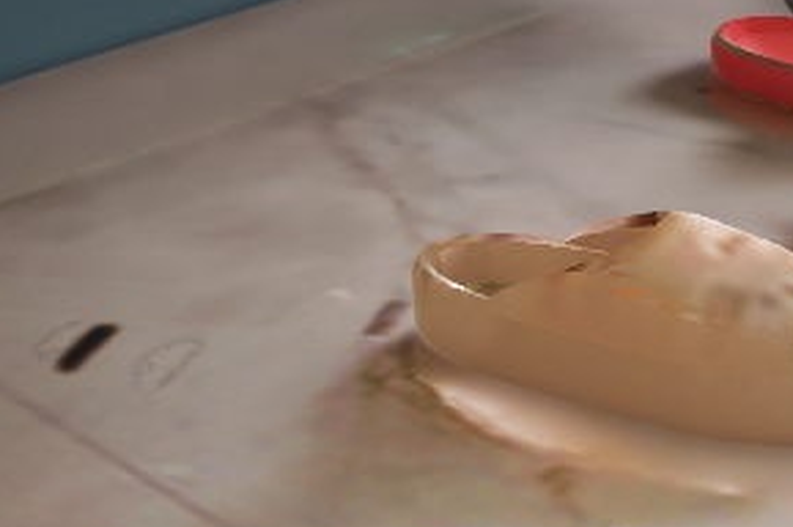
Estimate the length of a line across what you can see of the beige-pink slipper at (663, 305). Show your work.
Physical size ≈ 9.8 cm
Edges: (631, 419), (690, 214)
Size in the image = √((690 − 631)² + (419 − 214)²) = 213 px
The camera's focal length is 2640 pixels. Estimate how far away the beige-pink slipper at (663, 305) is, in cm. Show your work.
Depth = focal length × physical size / size in the image = 2640 × 9.8 / 213 = 121.5 cm
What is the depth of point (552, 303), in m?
1.19
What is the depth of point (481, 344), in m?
1.23
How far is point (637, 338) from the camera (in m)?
1.17
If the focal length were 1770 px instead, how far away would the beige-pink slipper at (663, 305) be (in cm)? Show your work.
Depth = focal length × physical size / size in the image = 1770 × 9.8 / 213 = 81.4 cm
